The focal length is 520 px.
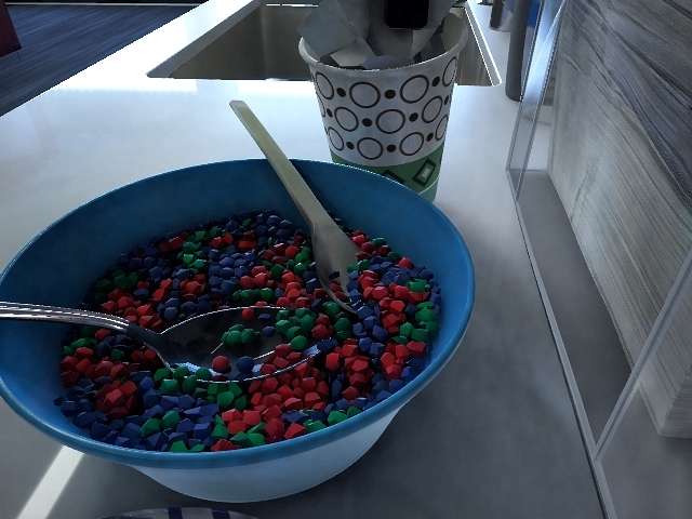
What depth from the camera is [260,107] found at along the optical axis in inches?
20.32

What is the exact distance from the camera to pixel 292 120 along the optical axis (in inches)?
19.16

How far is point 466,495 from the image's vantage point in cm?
18.7

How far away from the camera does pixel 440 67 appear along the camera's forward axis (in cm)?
25.1

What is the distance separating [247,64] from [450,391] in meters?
0.928

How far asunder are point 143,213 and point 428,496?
0.588ft

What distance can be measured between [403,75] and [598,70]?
0.111 meters

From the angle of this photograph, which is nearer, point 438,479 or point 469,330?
point 438,479

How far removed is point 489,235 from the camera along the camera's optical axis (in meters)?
0.325

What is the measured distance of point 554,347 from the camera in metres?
0.246

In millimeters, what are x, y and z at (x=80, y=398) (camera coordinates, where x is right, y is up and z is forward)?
(-92, -48, 178)

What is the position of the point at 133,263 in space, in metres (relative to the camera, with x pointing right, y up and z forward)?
(-0.097, -0.002, 0.237)

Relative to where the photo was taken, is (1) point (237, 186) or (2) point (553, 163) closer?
(1) point (237, 186)

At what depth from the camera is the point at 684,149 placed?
16.6 centimetres

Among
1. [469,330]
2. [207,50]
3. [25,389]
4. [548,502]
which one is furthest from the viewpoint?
[207,50]

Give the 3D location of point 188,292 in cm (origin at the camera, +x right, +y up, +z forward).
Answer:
(-7.1, -1.5, 23.2)

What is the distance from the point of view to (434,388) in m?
0.227

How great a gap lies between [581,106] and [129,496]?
0.991ft

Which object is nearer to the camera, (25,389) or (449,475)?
(25,389)

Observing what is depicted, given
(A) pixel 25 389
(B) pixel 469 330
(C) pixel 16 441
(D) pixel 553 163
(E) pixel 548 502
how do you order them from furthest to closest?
(D) pixel 553 163, (B) pixel 469 330, (C) pixel 16 441, (E) pixel 548 502, (A) pixel 25 389

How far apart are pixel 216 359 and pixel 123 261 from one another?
83 millimetres

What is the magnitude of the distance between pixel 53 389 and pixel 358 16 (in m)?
0.212

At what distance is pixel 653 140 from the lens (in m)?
0.191
